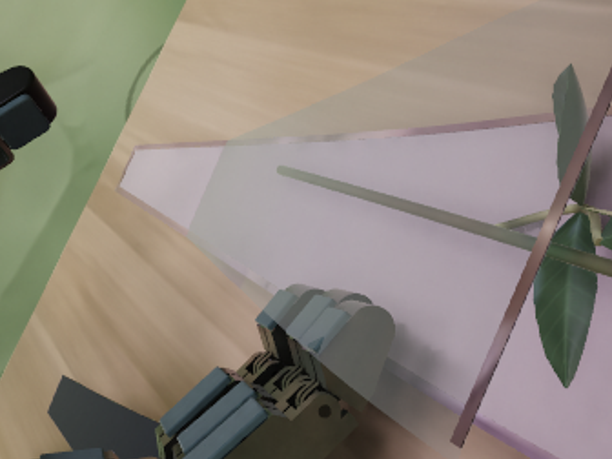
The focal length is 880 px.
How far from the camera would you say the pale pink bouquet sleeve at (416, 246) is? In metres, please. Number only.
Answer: 0.232
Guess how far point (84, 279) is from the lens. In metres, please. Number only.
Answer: 0.565
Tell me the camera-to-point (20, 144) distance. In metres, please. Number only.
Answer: 0.357
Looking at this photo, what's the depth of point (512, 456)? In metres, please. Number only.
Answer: 0.259
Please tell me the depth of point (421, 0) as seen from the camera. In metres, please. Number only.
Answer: 0.382
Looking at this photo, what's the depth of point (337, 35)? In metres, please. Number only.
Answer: 0.428
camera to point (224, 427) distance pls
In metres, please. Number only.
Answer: 0.270
